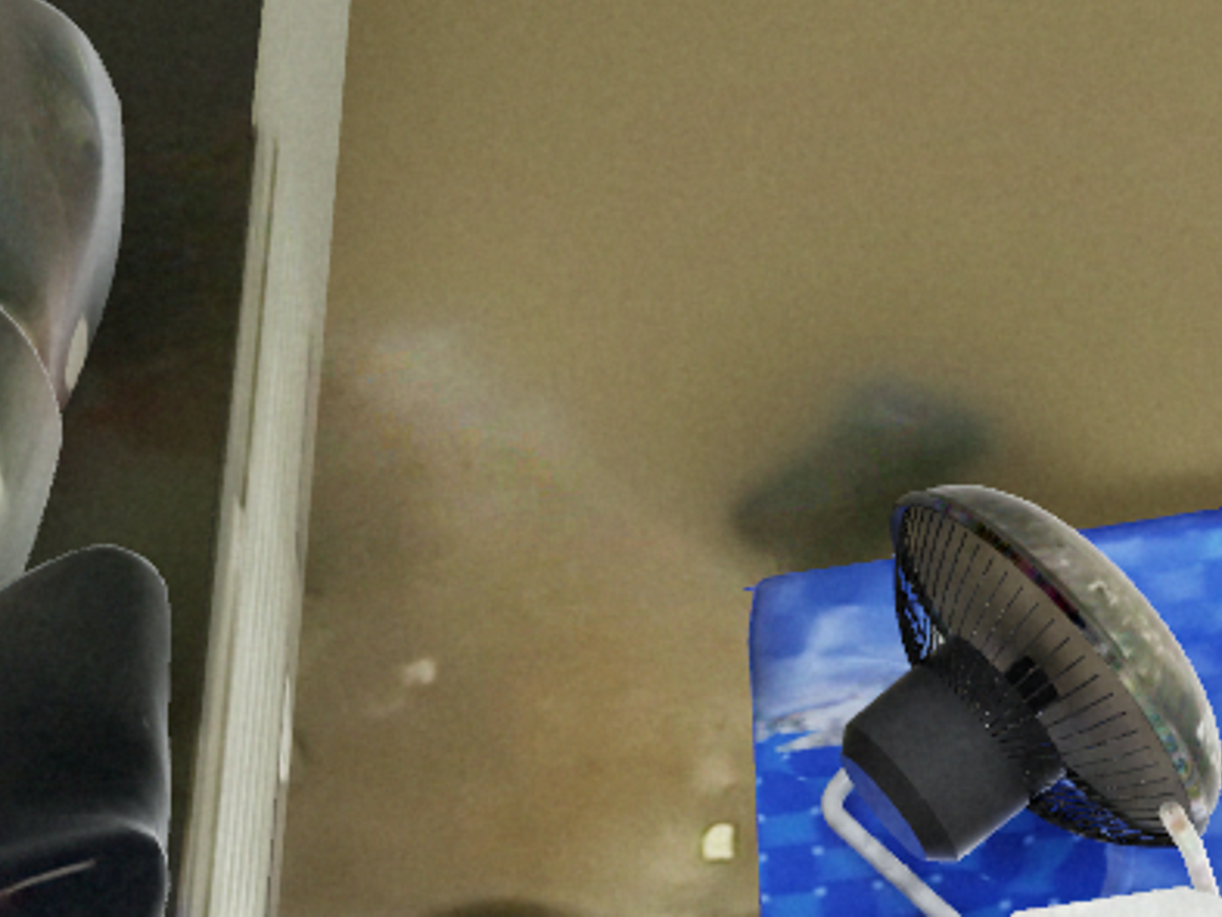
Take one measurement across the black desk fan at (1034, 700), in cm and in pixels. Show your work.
Actual size ~ 14.2 cm
Endpoints: (874, 700), (1205, 700)
Size in pixels = 1205 - 874 = 331 px
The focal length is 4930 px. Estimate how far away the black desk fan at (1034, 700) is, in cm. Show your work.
Depth = focal length * actual size / size in pixels = 4930 * 14.2 / 331 = 211.5 cm
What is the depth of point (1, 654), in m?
2.439
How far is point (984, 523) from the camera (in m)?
2.018
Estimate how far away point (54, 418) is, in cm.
260.6
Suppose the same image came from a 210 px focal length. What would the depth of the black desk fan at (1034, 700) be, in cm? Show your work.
Depth = focal length * actual size / size in pixels = 210 * 14.2 / 331 = 9.0 cm
